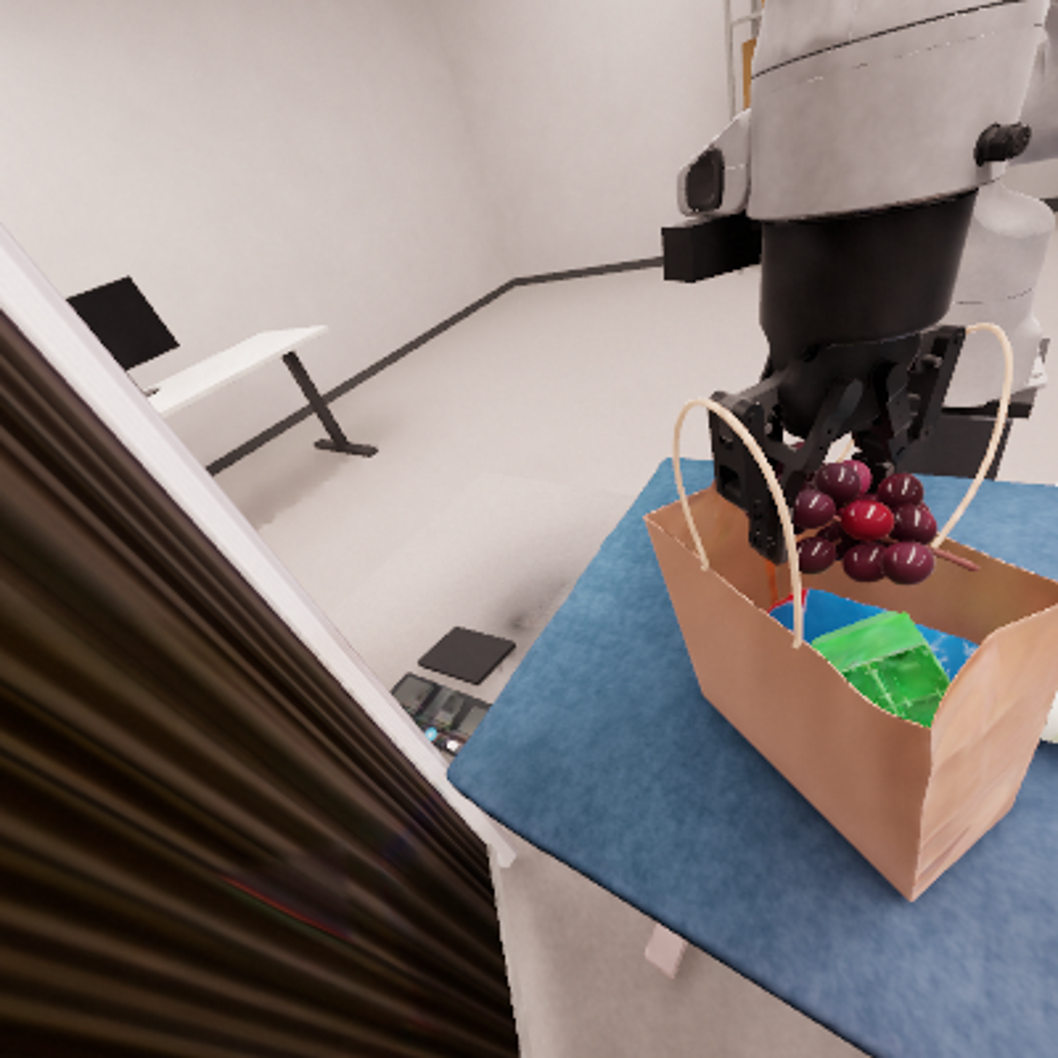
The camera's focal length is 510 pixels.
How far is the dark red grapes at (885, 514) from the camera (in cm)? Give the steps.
Real size ≈ 5.4 cm
Edges: (882, 579), (888, 476)
Apparent size = √((888 − 882)² + (579 − 476)²) = 103 px
Distance from the camera = focal length × real size ÷ apparent size = 510 × 5.4 ÷ 103 = 26.7 cm
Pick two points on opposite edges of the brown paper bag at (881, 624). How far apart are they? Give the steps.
Real size ≈ 26.9 cm
Edges: (698, 684), (1036, 574)
Apparent size = √((1036 − 698)² + (684 − 574)²) = 355 px
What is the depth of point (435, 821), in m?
0.83
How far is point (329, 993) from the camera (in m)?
0.45
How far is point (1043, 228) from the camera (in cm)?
59.8
